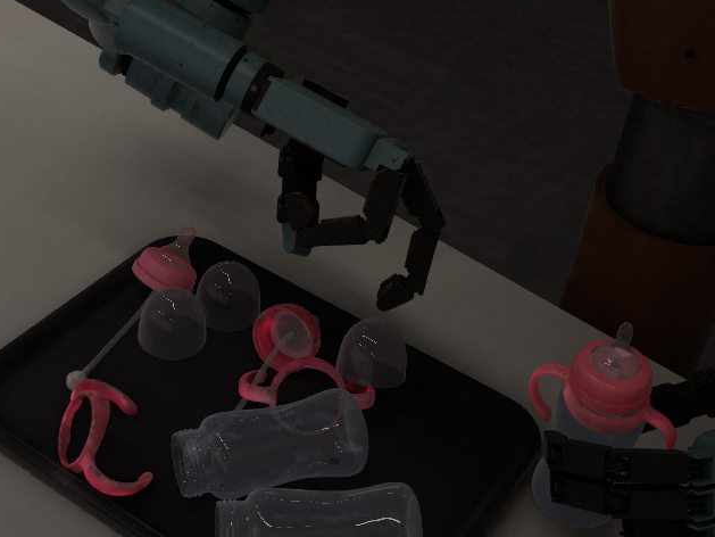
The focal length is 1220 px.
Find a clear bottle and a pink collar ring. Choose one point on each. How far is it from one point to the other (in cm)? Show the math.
Clear bottle: at (280, 436), depth ~ 92.5 cm
Pink collar ring: at (591, 372), depth ~ 87.9 cm
Difference across the image ~ 23.1 cm
Depth difference = 92.5 - 87.9 = 4.6 cm
Total distance = sqrt(difference across the image**2 + depth difference**2) = sqrt(23.1**2 + 4.6**2) = 23.6 cm
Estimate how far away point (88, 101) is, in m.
1.395
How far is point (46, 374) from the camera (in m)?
1.038
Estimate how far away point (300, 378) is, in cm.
106.2
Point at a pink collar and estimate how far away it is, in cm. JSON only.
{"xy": [273, 325], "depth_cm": 107.8}
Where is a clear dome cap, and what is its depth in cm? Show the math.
Position in the image: (171, 338)
Edges: (171, 286), (171, 360)
Size in the image = 360 - 286 = 74 px
Actual size ~ 6.4 cm
Distance = focal length * actual size / size in the image = 1220 * 6.4 / 74 = 105.5 cm
